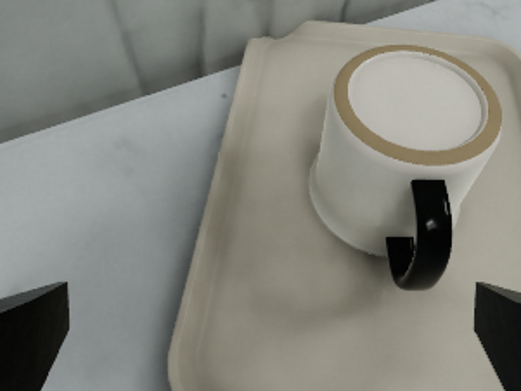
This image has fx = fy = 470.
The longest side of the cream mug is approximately 10 centimetres.
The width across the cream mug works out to 7 centimetres.
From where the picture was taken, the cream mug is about 20 centimetres away.
